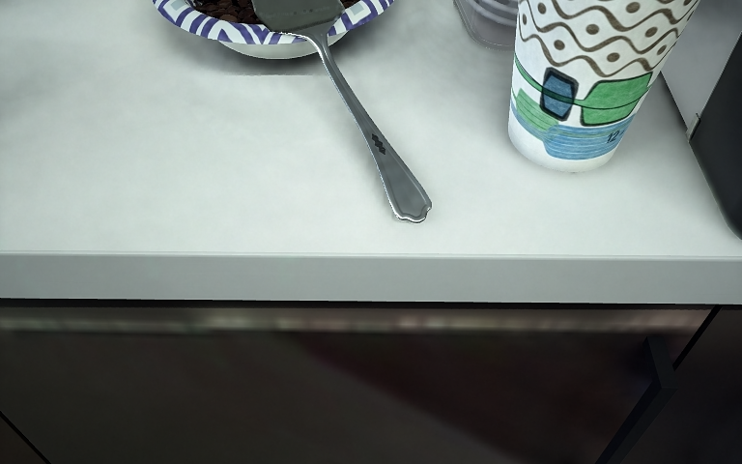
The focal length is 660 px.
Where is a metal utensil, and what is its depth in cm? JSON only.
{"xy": [275, 13], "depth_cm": 36.0}
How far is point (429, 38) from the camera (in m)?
0.42
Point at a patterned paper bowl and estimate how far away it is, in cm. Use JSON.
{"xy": [248, 39], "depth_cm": 35.2}
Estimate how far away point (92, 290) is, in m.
0.33
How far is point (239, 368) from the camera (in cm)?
42.3
